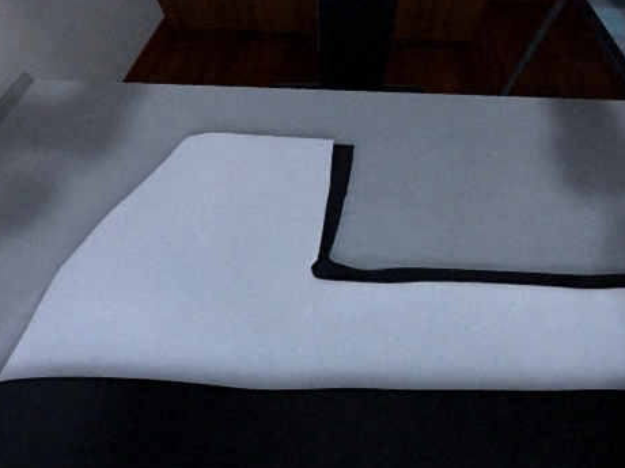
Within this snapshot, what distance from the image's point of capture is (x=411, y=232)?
30.4cm

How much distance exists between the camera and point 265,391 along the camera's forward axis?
254 millimetres

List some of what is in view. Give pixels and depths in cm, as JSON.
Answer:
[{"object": "cloth", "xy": [398, 274], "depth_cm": 28.7}]

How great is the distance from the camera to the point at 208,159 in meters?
0.343

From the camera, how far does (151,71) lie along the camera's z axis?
4.758ft

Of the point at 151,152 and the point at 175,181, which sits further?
the point at 151,152

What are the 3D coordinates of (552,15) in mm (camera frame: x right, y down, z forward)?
(667, -607, 696)

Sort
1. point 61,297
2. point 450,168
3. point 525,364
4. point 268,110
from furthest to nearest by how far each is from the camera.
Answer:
1. point 268,110
2. point 450,168
3. point 61,297
4. point 525,364

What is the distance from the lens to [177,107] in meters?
0.385

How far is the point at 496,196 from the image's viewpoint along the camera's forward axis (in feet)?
1.024

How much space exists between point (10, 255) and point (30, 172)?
0.324 ft

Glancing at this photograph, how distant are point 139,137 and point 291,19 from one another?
138.4cm

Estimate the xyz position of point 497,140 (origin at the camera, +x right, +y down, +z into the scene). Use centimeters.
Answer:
(22.7, -11.7, 33.8)

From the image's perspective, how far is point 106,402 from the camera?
0.259 m

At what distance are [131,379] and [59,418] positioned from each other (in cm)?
4.8

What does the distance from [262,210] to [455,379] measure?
0.219 metres

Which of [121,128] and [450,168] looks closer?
[450,168]

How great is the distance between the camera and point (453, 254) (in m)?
0.294
